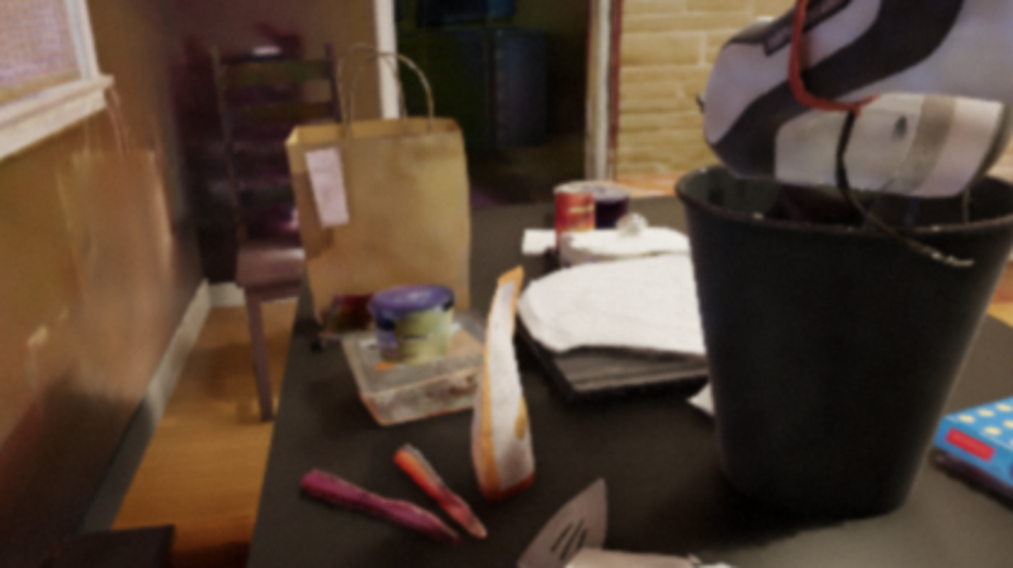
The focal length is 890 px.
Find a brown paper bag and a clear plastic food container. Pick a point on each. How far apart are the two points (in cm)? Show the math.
Brown paper bag: pixel (368, 209), depth ≈ 114.6 cm
Clear plastic food container: pixel (390, 404), depth ≈ 93.9 cm
Gap across the image ≈ 23.6 cm
Depth gap = 114.6 − 93.9 = 20.7 cm
Straight-line distance = √(gap across the image² + depth gap²) = √(23.6² + 20.7²) = 31.4 cm
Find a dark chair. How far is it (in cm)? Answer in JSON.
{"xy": [264, 271], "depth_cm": 253.8}
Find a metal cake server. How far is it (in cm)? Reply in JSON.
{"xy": [588, 501], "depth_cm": 74.7}
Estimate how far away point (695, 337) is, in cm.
103.3
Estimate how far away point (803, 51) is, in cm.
45.5
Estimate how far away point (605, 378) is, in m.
0.995
